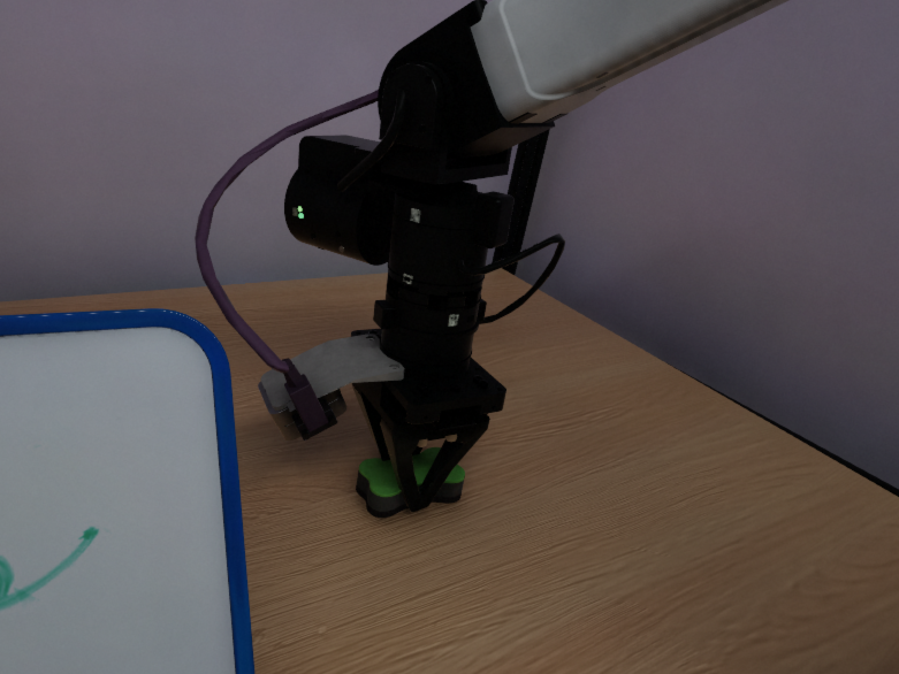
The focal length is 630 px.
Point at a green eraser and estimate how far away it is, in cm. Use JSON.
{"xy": [375, 485], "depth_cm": 40.8}
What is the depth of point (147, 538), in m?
0.182
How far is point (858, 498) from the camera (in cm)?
51.9
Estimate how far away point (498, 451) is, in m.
0.501
